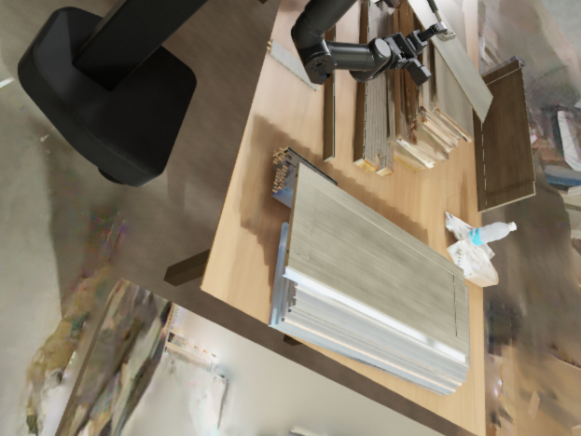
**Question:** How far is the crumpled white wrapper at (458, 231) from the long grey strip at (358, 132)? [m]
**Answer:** approx 0.60 meters

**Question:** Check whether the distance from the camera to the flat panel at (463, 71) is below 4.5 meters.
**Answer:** Yes

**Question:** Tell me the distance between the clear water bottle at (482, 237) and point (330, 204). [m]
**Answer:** Straight line: 0.93 meters.

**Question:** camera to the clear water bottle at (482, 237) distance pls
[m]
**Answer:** The depth is 2.12 meters.

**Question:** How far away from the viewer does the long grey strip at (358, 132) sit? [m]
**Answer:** It's 1.88 meters away.

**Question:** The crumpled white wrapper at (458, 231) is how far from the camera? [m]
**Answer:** I'd estimate 2.14 meters.

